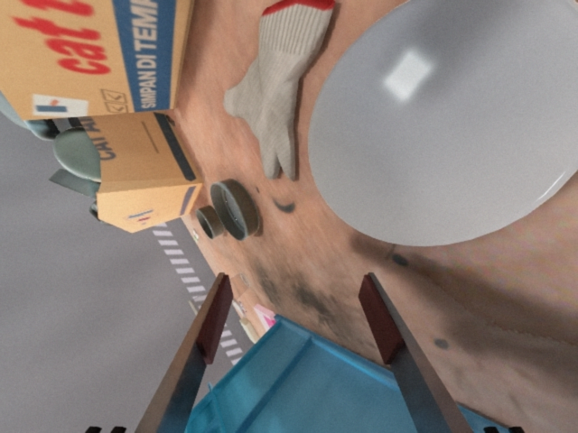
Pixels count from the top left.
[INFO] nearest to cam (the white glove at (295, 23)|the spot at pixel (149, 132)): The white glove at (295, 23).
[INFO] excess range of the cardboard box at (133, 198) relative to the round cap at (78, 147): 6 cm.
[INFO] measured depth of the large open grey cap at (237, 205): 28 cm.
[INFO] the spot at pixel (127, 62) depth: 23 cm.
